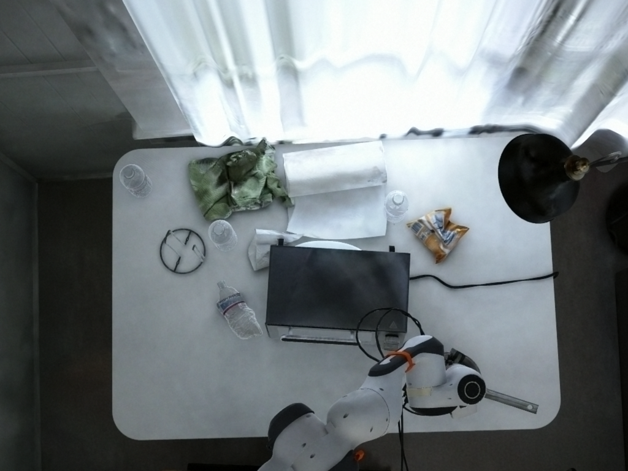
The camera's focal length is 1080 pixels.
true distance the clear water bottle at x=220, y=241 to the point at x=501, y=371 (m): 0.83
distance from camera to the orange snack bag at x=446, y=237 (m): 2.88
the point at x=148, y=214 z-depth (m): 2.97
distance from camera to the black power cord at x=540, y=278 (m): 2.90
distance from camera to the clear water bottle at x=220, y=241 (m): 2.79
